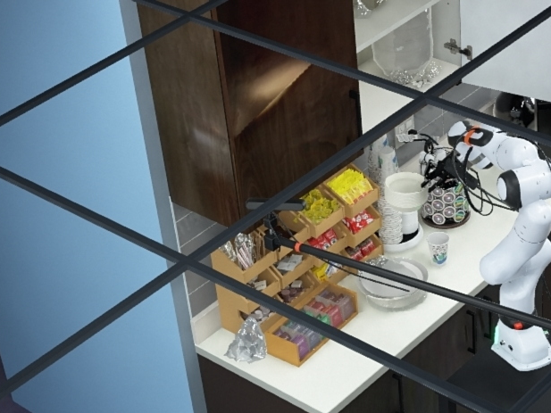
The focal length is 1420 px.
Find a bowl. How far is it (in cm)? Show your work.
Position in the image: (404, 188)
Edge pixels: (384, 192), (427, 192)
Apparent span = 427 - 384 = 43 px
Real span ≈ 14.4 cm
Depth = focal length * real span / apparent span = 1420 * 14.4 / 43 = 475.5 cm
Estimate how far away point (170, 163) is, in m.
4.525
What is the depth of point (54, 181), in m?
4.948
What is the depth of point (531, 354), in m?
4.588
